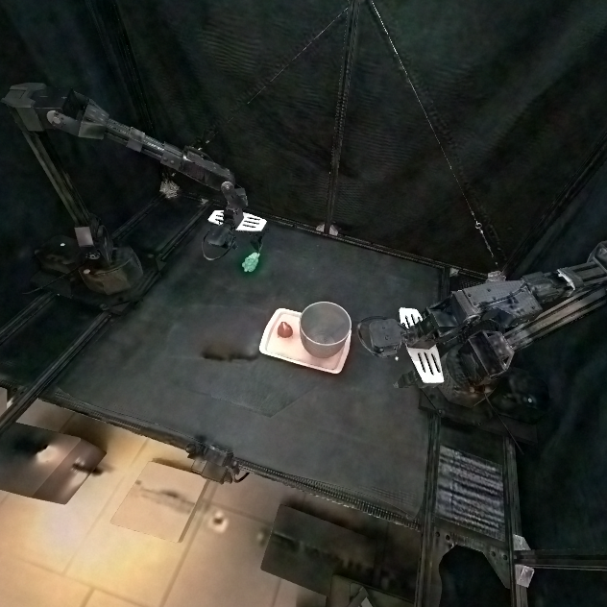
Input: Could you estimate how far the point at 515,576 is from the camera?
Output: 21.6 inches.
Input: Could you estimate how far the grey bin at 326,321 is from the camera?
Output: 33.1 inches.
Input: Could you estimate how far the point at 63,229 is from the camera?
Output: 37.4 inches.
Input: Could you estimate how far the point at 253,157 is from the camera?
Output: 39.6 inches.
